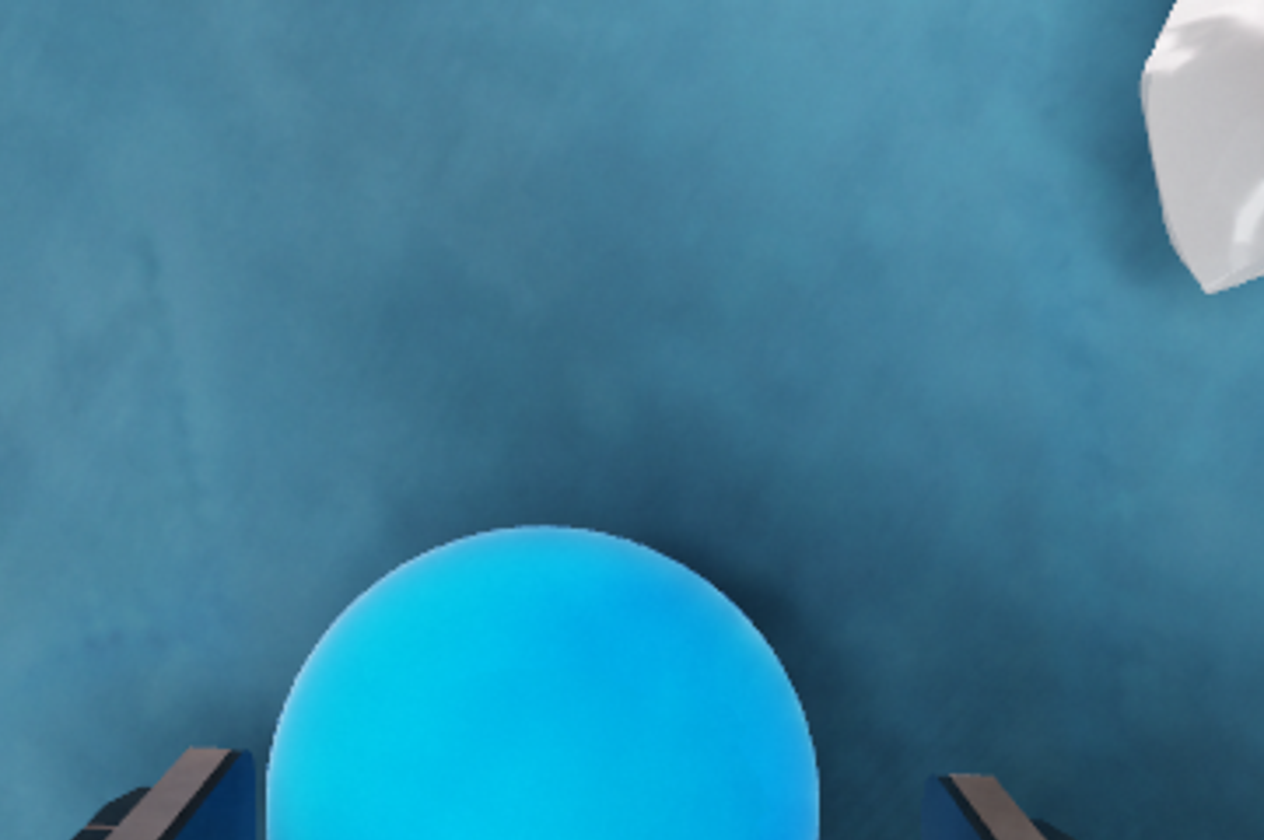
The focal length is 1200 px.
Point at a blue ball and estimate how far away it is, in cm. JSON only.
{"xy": [516, 705], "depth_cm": 11.5}
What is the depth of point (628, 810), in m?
0.113
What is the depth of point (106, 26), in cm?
15.8
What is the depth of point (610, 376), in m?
0.165
